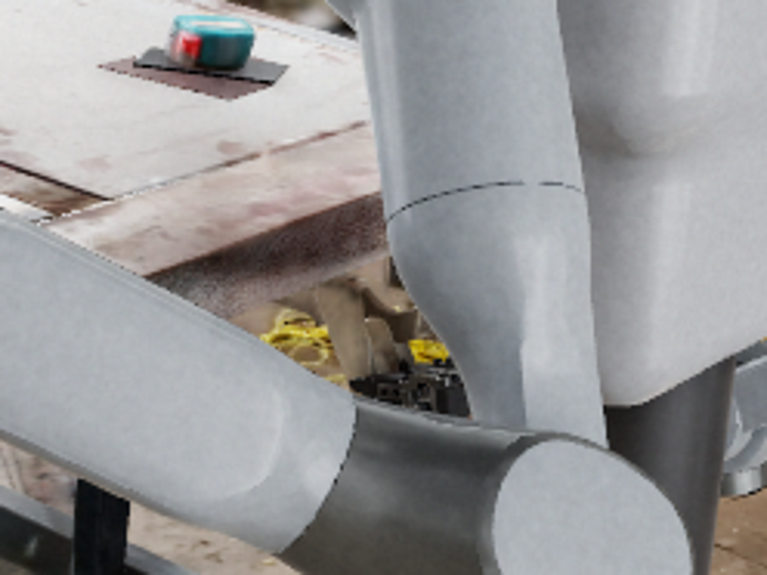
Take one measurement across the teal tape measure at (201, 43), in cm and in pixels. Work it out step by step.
Actual size ≈ 6.9 cm
Endpoints: (164, 43), (252, 43)
Size in pixels = 252 - 164 = 88 px
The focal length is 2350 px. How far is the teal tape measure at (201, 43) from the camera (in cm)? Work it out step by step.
Depth = focal length * actual size / size in pixels = 2350 * 6.9 / 88 = 184.3 cm
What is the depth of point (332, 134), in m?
1.710
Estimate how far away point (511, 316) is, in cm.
99.2
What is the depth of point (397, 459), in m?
0.917
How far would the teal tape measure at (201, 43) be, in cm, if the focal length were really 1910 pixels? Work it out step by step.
Depth = focal length * actual size / size in pixels = 1910 * 6.9 / 88 = 149.8 cm
